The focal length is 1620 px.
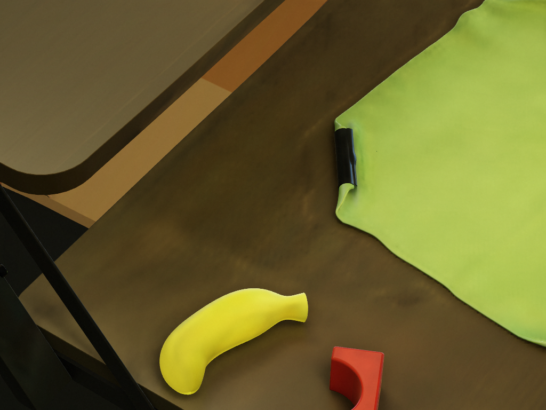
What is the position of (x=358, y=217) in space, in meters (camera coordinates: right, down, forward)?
(0.052, 0.007, 0.996)

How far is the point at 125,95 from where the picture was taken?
883 mm

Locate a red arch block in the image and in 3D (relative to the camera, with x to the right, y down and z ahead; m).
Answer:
[348,363], at (0.041, 0.086, 0.883)

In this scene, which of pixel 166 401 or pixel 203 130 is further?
pixel 203 130

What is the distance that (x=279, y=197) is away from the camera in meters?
1.010

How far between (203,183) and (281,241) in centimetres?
6.9

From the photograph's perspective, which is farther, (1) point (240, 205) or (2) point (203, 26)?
(1) point (240, 205)

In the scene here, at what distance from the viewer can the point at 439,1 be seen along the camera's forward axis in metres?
1.144

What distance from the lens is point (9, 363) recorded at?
0.919 m

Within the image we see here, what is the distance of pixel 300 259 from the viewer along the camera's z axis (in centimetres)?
97.4

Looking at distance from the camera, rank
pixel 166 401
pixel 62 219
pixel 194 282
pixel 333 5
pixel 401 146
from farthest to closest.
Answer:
1. pixel 62 219
2. pixel 333 5
3. pixel 401 146
4. pixel 194 282
5. pixel 166 401

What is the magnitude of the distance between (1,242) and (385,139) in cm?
42.6

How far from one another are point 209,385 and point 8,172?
167 millimetres

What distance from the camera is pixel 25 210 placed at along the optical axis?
1.286 meters

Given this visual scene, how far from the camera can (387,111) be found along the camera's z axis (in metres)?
1.062

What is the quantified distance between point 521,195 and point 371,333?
0.147 metres

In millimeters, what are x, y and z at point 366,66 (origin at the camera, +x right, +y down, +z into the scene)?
(63, -93, 1096)

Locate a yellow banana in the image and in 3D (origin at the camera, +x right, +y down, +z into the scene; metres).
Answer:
(238, 321), at (-0.019, 0.065, 0.909)

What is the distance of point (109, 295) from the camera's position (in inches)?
37.51
